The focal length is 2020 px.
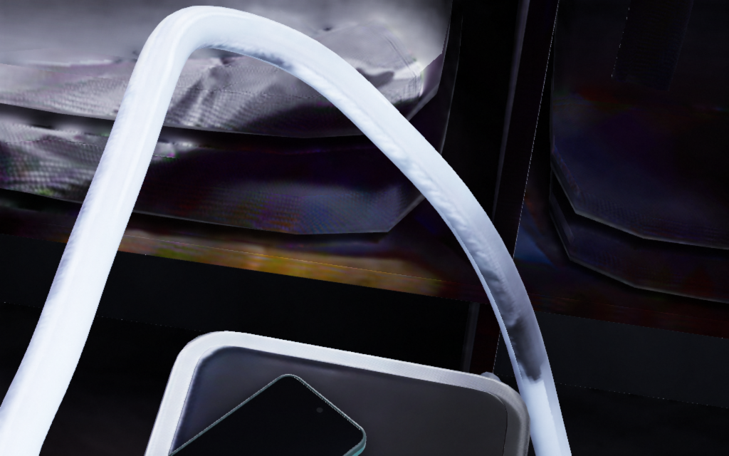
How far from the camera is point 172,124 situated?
59.56 inches

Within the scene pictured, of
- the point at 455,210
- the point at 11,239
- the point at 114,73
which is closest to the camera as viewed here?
the point at 455,210

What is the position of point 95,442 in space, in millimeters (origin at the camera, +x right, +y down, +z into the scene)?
(-279, 222, 2099)

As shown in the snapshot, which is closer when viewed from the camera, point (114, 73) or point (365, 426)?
point (365, 426)

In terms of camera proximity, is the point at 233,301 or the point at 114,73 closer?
the point at 114,73

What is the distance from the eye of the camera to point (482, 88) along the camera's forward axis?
1721 millimetres

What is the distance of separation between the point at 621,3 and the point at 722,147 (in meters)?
0.184

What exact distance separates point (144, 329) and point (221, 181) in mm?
715

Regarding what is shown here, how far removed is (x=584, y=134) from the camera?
1.556m

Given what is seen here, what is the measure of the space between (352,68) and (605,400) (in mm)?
1021

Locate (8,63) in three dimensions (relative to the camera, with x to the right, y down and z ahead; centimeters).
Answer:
(-26.1, -12.1, 148.4)

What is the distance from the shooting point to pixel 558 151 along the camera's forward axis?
1.552 m

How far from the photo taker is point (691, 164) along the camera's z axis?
153.7cm

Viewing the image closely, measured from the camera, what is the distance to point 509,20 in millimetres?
1789

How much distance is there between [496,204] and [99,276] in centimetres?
54.1

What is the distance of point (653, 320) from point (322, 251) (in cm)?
26.2

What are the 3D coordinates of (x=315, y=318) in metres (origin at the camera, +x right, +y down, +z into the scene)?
(-0.053, 0.098, 2.181)

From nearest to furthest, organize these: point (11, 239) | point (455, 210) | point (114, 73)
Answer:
point (455, 210)
point (114, 73)
point (11, 239)

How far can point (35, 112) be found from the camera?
5.068 feet

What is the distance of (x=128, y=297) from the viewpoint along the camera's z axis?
7.205 feet

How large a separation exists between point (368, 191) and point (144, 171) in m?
0.466

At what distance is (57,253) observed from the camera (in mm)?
2162

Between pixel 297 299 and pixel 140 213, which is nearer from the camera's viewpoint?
pixel 140 213
